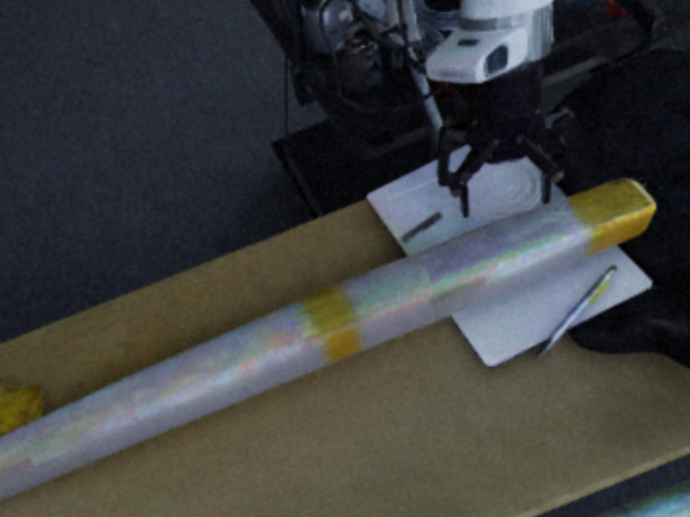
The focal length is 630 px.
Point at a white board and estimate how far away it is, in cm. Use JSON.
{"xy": [522, 327], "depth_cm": 68.2}
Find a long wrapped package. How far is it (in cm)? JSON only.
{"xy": [92, 428], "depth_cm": 66.7}
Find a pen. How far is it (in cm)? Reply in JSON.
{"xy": [556, 335], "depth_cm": 65.9}
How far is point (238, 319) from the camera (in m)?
0.786
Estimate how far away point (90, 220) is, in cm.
202.1
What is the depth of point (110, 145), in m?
2.220
